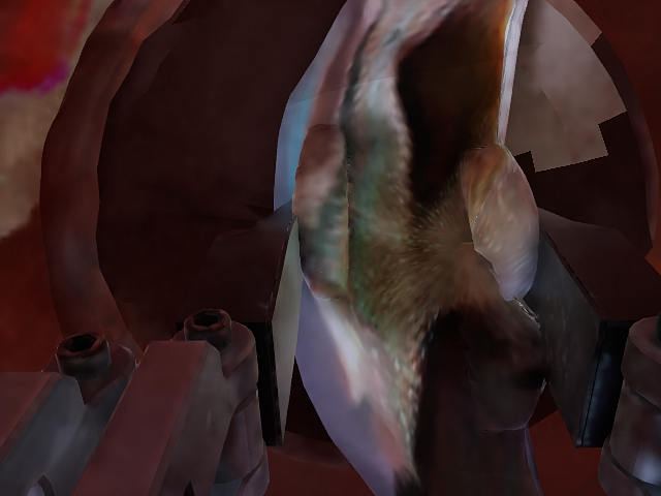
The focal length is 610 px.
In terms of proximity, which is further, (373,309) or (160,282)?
(160,282)

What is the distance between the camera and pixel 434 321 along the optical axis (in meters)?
0.12

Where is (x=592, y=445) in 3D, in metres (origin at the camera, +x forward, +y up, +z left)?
(0.081, -0.027, -0.035)

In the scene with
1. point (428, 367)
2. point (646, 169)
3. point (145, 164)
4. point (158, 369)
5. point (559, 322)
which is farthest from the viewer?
point (145, 164)

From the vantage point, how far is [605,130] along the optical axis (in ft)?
0.47

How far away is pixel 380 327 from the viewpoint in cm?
11.9

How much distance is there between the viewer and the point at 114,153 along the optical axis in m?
0.18

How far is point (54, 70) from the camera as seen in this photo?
15.0 cm

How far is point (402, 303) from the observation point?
117 millimetres

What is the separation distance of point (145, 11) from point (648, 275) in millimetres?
157

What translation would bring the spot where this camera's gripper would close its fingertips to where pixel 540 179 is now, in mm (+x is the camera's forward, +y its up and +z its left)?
(25, 9, -40)

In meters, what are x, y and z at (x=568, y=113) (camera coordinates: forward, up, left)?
(0.143, 0.032, -0.056)

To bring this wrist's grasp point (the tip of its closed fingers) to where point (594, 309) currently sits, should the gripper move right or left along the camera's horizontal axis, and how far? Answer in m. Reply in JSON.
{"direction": "right", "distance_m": 0.018}

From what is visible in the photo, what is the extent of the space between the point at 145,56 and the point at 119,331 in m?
0.09

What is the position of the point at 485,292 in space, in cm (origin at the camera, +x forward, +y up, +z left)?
(10.1, -0.8, -2.6)

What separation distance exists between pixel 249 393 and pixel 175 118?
11.3 cm

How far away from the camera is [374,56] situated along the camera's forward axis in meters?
0.12

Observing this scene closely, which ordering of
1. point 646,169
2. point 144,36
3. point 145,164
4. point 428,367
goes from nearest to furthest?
1. point 428,367
2. point 646,169
3. point 145,164
4. point 144,36

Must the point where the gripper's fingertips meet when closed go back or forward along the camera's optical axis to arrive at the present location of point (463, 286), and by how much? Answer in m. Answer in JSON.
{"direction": "back", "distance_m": 0.024}

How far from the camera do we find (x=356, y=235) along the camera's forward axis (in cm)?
11.9

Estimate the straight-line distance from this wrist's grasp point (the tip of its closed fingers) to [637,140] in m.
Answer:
0.06

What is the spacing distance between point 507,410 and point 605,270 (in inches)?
1.16

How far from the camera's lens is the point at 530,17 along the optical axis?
140mm

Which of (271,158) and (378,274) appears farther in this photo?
(271,158)

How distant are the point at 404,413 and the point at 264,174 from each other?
79 mm

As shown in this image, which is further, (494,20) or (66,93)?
(66,93)
